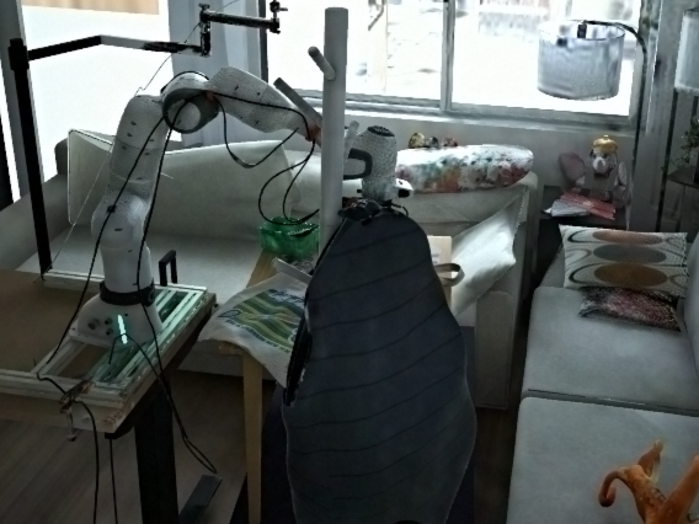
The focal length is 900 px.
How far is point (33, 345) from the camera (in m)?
2.301
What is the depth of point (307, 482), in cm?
157.0
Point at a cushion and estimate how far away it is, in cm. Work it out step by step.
Location: (639, 301)
Edges: (580, 298), (676, 312)
Span in pixels = √((676 − 580)² + (312 − 298)²) = 97 px
Physical span ≈ 33.9 cm
Depth = focal length × physical span ÷ span in pixels = 900 × 33.9 ÷ 97 = 314.5 cm
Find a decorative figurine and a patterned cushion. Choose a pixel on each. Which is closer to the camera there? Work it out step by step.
Decorative figurine: pixel (602, 162), depth ≈ 376.1 cm
Patterned cushion: pixel (586, 267), depth ≈ 334.7 cm
Comparison: 334.7 < 376.1
Closer to the camera: patterned cushion
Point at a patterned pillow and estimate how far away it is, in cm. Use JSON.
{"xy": [449, 175], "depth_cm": 366.2}
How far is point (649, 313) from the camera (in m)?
3.119
